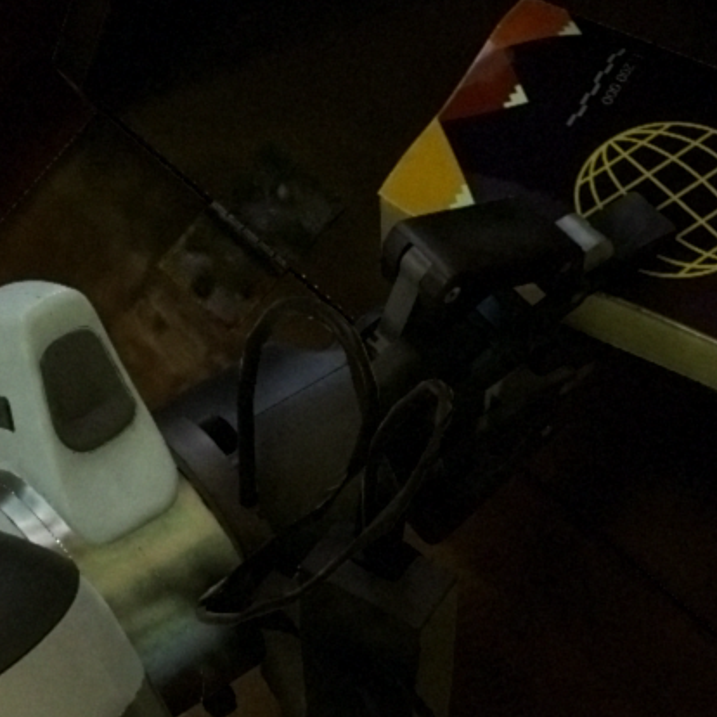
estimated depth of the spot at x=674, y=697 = 32.0 inches
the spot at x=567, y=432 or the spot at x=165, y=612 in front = the spot at x=165, y=612
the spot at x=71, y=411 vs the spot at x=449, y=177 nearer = the spot at x=71, y=411
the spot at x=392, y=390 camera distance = 26.3 inches
